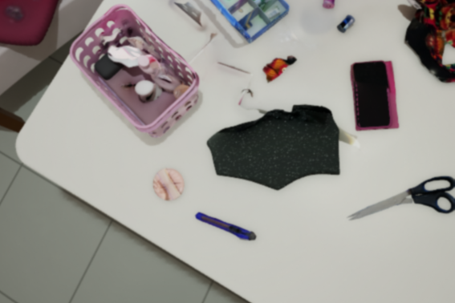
Of the two, the large black handled scissors at [424, 195] and the blue organizer box at [244, 7], which is closest to the camera? Answer in a sentence.
I'd say the large black handled scissors.

Not the length, the width: how wide is the phone? No need to be exact. Tell me briefly.
Maybe 0.09 m.

What's the range from the camera to the black speckled cloth at [294, 153]? No need to be exact. Answer in a sentence.
Its depth is about 0.87 m.

Measure the width of the pink disc from the image. No need to be exact. Answer in a sentence.
I'd put it at 0.07 m.

How long do you think the phone is? No need to be exact. Tell me briefly.
Probably 0.15 m.

Across, is the black speckled cloth at [294, 153] bigger than 0.2 m? True or false?
False

What is the real-world size of the black speckled cloth at [294, 153] at its longest? No need to be exact. Tell me briefly.
0.27 m, roughly.

